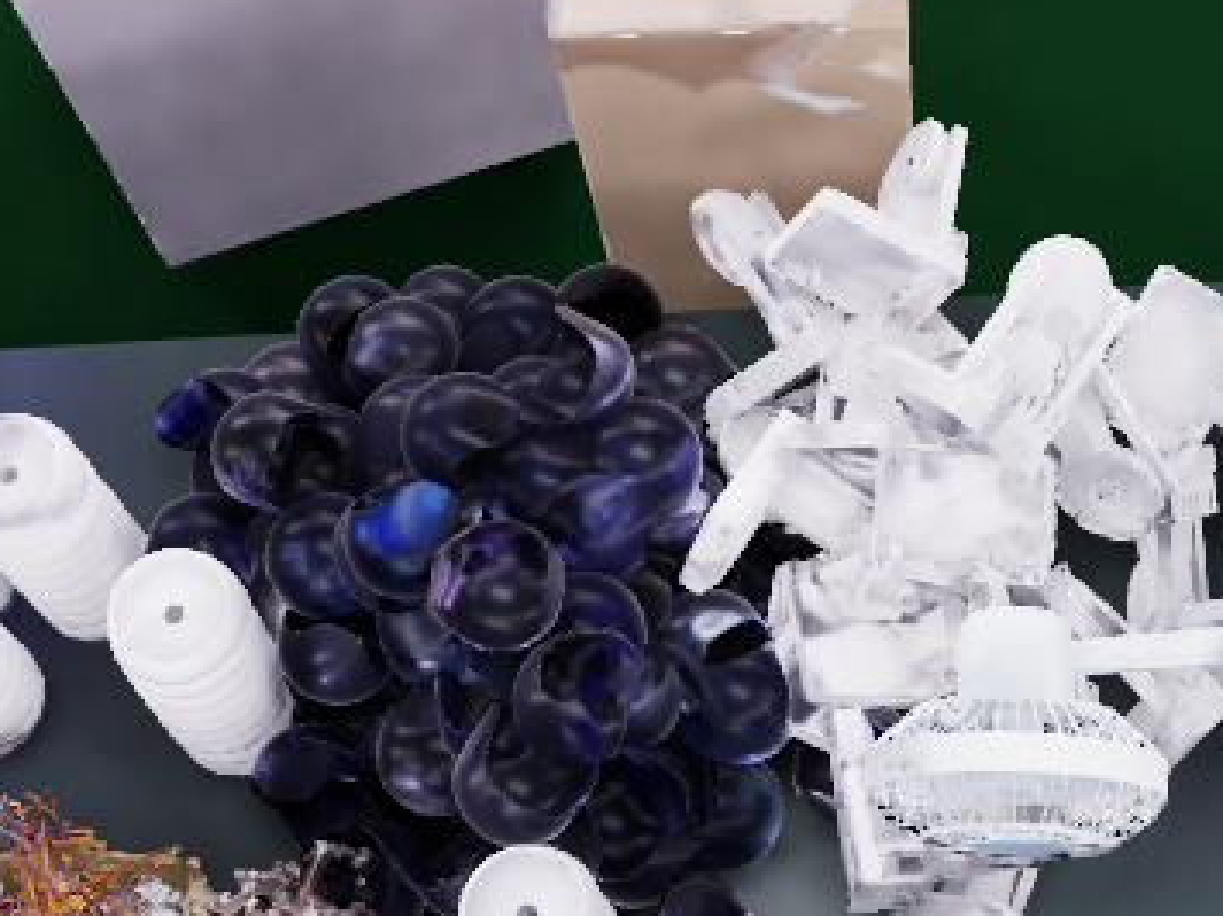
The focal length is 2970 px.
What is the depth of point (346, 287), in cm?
254.2
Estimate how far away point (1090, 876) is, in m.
2.410
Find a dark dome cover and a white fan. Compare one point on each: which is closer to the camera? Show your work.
Dark dome cover: at (597, 742), depth ≈ 222.9 cm
White fan: at (990, 769), depth ≈ 198.7 cm
Depths: 198.7 < 222.9
Closer to the camera: white fan
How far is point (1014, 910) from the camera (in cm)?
237.2
